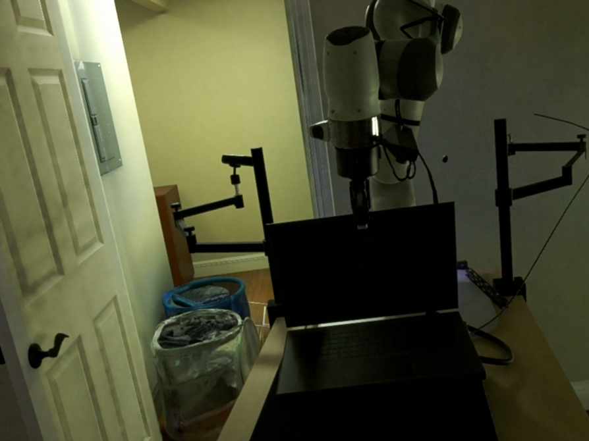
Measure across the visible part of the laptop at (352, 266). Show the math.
True size ≈ 33.8 cm
Edges: (276, 276), (456, 254)
Size in pixels = √((456 - 276)² + (276 - 254)²) = 181 px
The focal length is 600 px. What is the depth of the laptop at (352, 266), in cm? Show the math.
Distance = focal length · true size / size in pixels = 600 · 33.8 / 181 = 112.0 cm
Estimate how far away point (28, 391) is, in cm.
150.0
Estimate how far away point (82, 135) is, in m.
2.04
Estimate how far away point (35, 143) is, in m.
1.70
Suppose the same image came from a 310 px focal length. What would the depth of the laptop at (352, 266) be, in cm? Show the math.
Distance = focal length · true size / size in pixels = 310 · 33.8 / 181 = 57.9 cm
